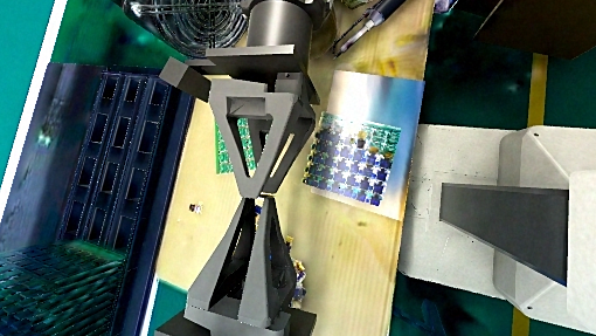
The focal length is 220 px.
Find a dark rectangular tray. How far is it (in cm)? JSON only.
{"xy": [141, 138], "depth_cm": 38.7}
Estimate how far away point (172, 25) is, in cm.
32.4
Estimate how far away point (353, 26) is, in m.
0.342
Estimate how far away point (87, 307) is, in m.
0.322
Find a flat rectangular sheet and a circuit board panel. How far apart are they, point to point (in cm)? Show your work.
Flat rectangular sheet: at (397, 112), depth ≈ 31.4 cm
Circuit board panel: at (380, 182), depth ≈ 30.5 cm
Gap across the image ≈ 9.9 cm
Depth gap = 31.4 - 30.5 = 0.9 cm
Straight-line distance = √(gap across the image² + depth gap²) = √(9.9² + 0.9²) = 9.9 cm
